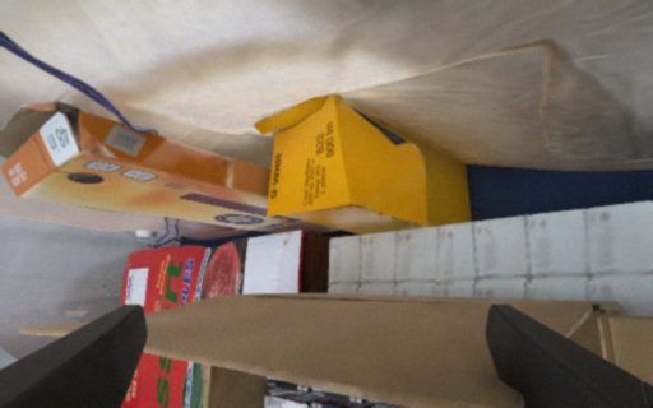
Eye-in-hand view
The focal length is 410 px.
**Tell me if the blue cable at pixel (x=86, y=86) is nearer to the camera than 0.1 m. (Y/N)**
N

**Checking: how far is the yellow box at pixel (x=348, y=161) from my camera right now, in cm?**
It's 32.5 cm away.

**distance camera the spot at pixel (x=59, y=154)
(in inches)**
The depth is 11.5 in.

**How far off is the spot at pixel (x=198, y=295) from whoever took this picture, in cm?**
That's 55.2 cm.

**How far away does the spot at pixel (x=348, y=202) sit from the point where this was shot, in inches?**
That's 12.4 in.

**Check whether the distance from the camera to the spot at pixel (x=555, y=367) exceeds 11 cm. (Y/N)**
N

